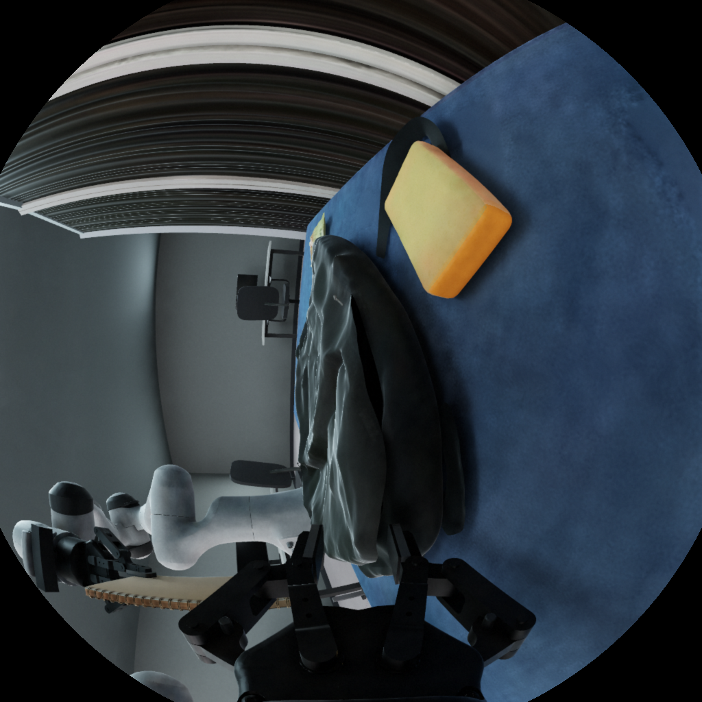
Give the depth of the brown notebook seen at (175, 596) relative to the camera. Maybe 124 mm.
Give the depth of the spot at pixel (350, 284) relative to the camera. Maybe 206 mm.
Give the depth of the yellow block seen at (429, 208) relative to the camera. Maybe 147 mm.
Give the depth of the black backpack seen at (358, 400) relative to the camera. Maybe 161 mm.
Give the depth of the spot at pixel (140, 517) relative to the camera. Maybe 485 mm.
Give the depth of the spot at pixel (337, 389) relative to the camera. Maybe 193 mm.
